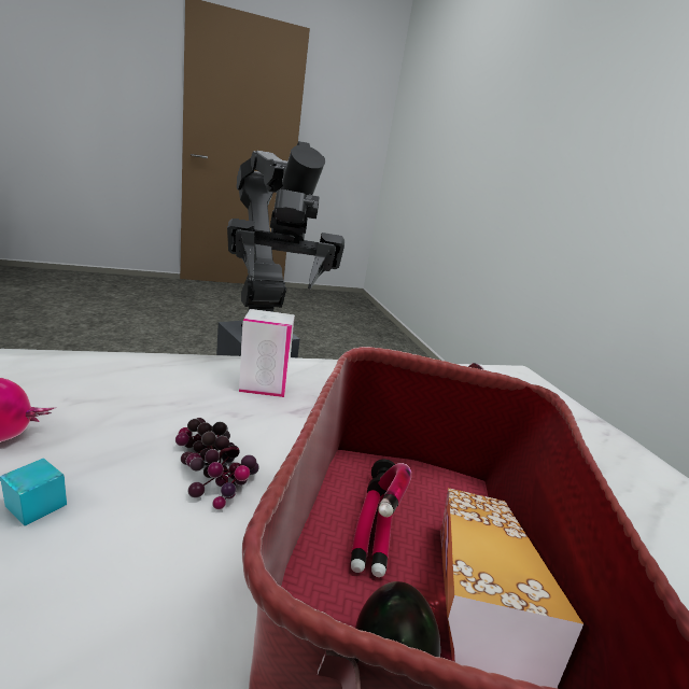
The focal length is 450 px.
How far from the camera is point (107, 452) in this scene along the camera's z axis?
0.555m

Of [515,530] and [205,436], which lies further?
[205,436]

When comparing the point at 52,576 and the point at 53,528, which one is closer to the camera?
the point at 52,576

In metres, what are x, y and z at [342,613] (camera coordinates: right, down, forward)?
(-0.001, 0.240, 0.398)

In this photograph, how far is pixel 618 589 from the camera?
30.8cm

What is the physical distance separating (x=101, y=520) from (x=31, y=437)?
0.188m

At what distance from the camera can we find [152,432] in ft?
1.996

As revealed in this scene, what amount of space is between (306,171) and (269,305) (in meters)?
0.359

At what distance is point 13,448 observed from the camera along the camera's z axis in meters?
0.537

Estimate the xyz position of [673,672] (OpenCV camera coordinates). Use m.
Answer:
(0.184, 0.183, 0.249)

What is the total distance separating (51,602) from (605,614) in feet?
1.421

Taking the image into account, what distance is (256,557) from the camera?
246mm

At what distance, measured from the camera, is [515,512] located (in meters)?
0.503

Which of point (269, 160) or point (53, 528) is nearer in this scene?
point (53, 528)

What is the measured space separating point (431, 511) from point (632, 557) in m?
0.255

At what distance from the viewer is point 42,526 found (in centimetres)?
43.9

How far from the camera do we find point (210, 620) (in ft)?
1.240
